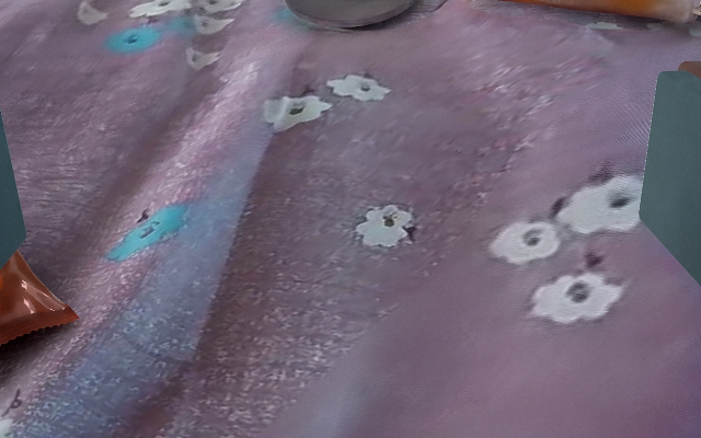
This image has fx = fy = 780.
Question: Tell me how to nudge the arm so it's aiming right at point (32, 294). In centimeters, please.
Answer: 9.1 cm left, 8.4 cm down

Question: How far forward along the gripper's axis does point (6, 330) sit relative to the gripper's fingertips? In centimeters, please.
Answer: ~9.3 cm

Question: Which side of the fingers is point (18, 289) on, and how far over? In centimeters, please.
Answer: 9.5 cm left

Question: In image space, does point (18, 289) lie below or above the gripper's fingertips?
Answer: below

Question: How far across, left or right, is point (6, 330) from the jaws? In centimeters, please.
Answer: 9.6 cm left

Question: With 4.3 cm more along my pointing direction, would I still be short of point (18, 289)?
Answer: yep

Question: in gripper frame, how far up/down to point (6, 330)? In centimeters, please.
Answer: 9.0 cm down

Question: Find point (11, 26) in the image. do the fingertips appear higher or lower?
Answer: lower

